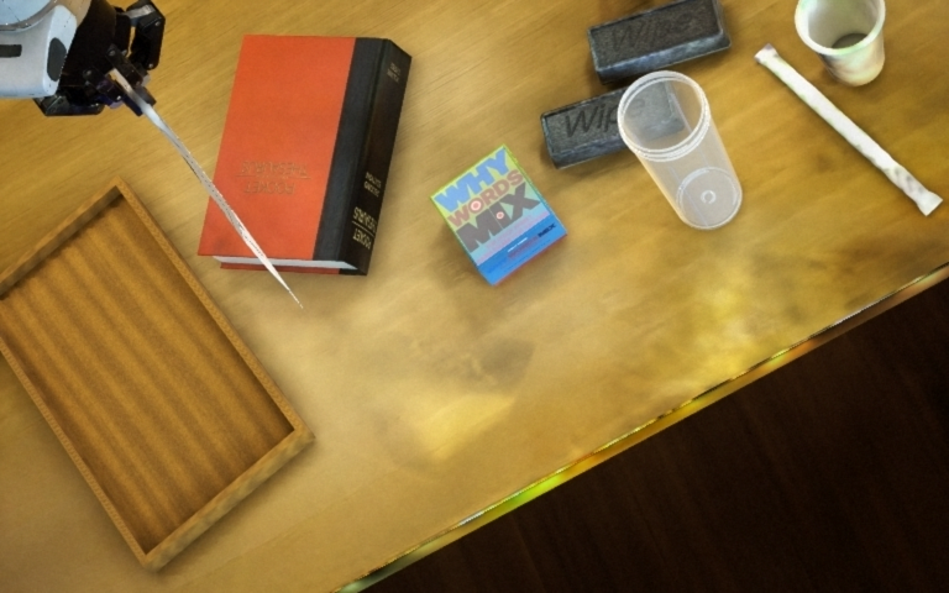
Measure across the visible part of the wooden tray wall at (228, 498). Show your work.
Actual size ≈ 20.2 cm
Edges: (145, 568), (310, 430)
Size in the image = √((310 − 145)² + (568 − 430)²) = 215 px
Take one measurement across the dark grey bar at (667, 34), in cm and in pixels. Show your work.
Actual size ≈ 13.1 cm
Edges: (591, 57), (725, 17)
Size in the image = √((725 − 591)² + (57 − 17)²) = 140 px
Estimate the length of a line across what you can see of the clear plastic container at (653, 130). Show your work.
Actual size ≈ 7.1 cm
Edges: (643, 166), (720, 136)
Size in the image = √((720 − 643)² + (166 − 136)²) = 83 px
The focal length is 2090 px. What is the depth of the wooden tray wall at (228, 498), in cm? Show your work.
Depth = focal length × actual size ÷ size in the image = 2090 × 20.2 ÷ 215 = 196.4 cm
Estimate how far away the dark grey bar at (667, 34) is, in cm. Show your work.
Depth = focal length × actual size ÷ size in the image = 2090 × 13.1 ÷ 140 = 195.6 cm
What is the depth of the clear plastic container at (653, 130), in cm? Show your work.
Depth = focal length × actual size ÷ size in the image = 2090 × 7.1 ÷ 83 = 178.8 cm
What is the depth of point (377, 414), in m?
1.966
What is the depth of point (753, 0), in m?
1.989
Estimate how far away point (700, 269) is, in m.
1.914
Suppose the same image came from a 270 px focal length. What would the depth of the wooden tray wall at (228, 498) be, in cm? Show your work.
Depth = focal length × actual size ÷ size in the image = 270 × 20.2 ÷ 215 = 25.4 cm
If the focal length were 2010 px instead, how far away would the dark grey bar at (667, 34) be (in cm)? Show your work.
Depth = focal length × actual size ÷ size in the image = 2010 × 13.1 ÷ 140 = 188.1 cm
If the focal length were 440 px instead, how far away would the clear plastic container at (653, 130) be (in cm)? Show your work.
Depth = focal length × actual size ÷ size in the image = 440 × 7.1 ÷ 83 = 37.6 cm
